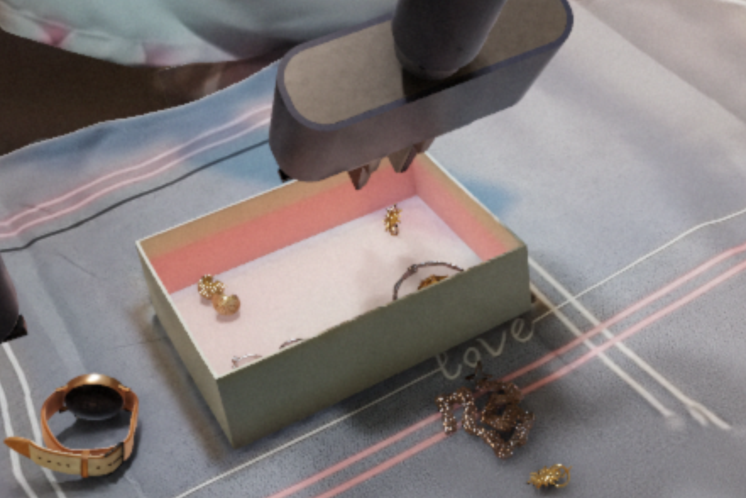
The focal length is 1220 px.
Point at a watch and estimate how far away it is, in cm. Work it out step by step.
Position in the image: (100, 397)
Opposite edges: (47, 468), (127, 388)
Apparent size = sqrt((127 - 47)**2 + (468 - 388)**2) = 113 px
Physical size ~ 6.3 cm
Depth = focal length * physical size / apparent size = 1220 * 6.3 / 113 = 68.0 cm
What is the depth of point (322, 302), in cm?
78.4
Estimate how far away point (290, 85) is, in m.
0.598
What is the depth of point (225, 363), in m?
0.748
